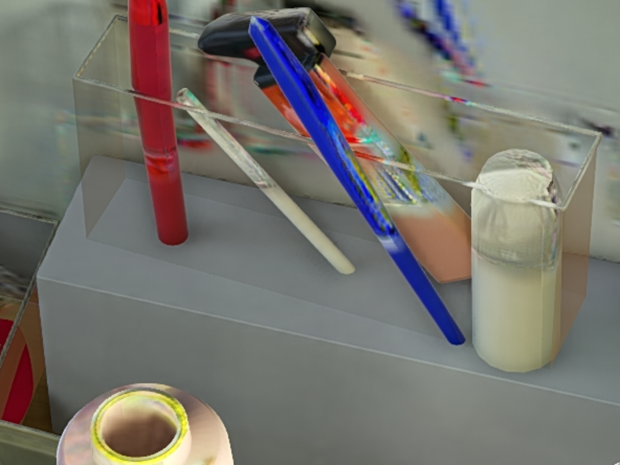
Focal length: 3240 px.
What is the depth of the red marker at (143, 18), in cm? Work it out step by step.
Real span ~ 1.5 cm
Edges: (127, 19), (168, 17)
Span in pixels = sqrt((168 - 127)**2 + (19 - 17)**2) = 41 px
Depth = focal length * real span / span in pixels = 3240 * 1.5 / 41 = 118.5 cm
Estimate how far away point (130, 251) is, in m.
1.276
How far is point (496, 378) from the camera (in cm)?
122.6
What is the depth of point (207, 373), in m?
1.277
